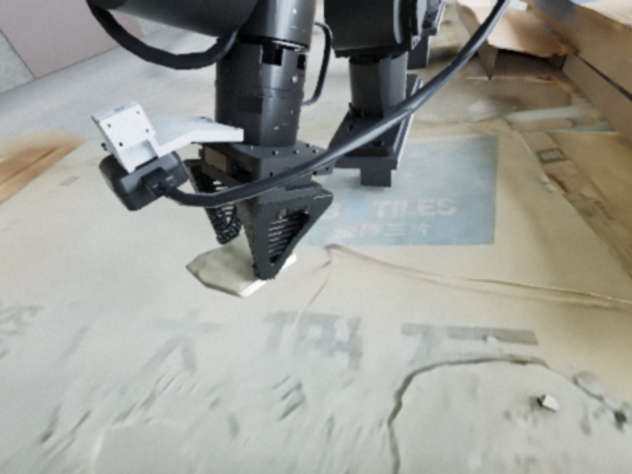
Does pixel (627,4) lie farther from the camera than pixel (29,433)? True or false? Answer: True.
Please tell me the depth of pixel (586,311) as seen from the camera. Give it in cm. Leave out the unit. Answer: 29.2
How far back from the lens is pixel (19,466)? Give it in cm. Leave out the unit. Answer: 23.9
Does pixel (460,398) fall at a range of less than 13 cm from the camera? True or false? Answer: False.
how far is pixel (574,249) from pixel (368,8) in real life
Give it in cm. Leave out the unit. Answer: 30.2
From this vantage point, how far off is pixel (574,249)? Give it in cm. Leave out the unit. Answer: 33.6
Camera distance of pixel (368,8)? Give it in cm. Leave out the unit. Answer: 28.4
What's the spatial distance between pixel (627,4) and pixel (586,311)? Give it in cm. Leave out the unit. Answer: 51.9
